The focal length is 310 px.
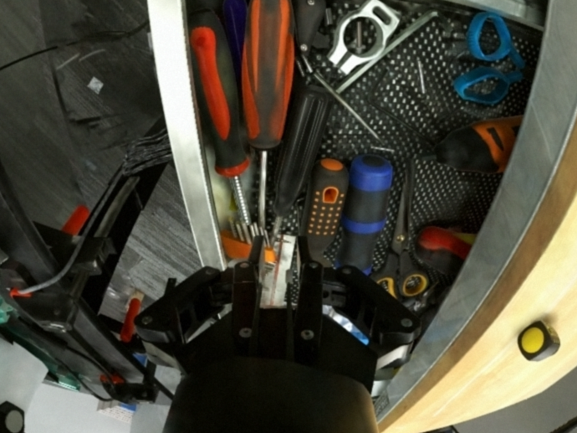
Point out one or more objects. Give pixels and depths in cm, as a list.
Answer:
- orange grey screwdriver [265,90]: 17.1 cm
- long metal rod [365,65]: 18.5 cm
- blue scissors [498,22]: 15.1 cm
- red black screwdriver [227,146]: 20.5 cm

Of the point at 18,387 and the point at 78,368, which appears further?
the point at 78,368

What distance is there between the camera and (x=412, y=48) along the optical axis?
0.181 meters

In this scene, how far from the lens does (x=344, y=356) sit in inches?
4.52

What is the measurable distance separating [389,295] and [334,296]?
0.108 feet

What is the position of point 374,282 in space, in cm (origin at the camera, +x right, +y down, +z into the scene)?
(4.5, 3.4, 15.4)

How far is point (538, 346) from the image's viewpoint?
0.177 m

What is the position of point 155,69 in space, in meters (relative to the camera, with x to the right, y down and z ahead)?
(-0.400, -0.440, 0.800)

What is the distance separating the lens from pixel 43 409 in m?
1.117

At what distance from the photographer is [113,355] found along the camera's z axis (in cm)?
36.2

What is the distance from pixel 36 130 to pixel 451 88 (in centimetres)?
134.6

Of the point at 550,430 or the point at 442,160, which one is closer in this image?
the point at 442,160

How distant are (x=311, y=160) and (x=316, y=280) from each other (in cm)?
9.0

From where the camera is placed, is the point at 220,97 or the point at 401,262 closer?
the point at 220,97

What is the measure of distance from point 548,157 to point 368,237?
0.495 feet

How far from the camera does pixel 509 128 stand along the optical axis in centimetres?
18.4

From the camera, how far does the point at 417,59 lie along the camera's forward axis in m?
0.186

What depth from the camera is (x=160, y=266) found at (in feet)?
4.577
